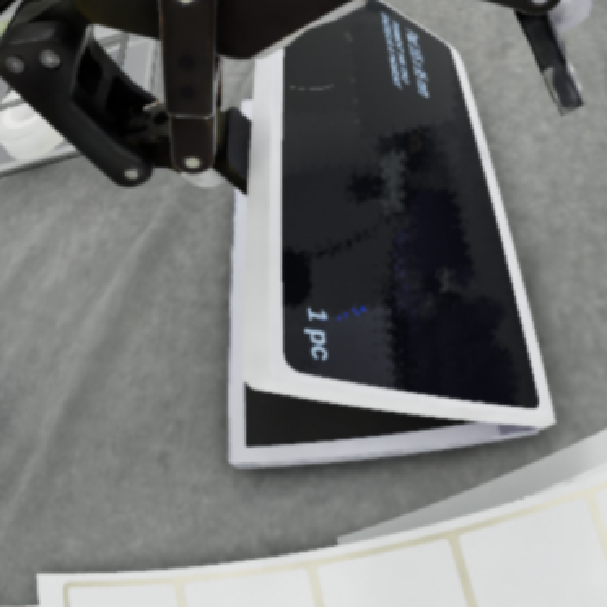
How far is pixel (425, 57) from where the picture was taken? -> 9.9 inches
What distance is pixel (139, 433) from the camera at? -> 9.7 inches
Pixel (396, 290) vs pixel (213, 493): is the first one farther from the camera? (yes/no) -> No
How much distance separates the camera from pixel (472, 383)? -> 6.9 inches
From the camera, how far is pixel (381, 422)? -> 8.6 inches
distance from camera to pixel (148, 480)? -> 9.3 inches
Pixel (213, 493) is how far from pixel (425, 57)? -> 8.2 inches
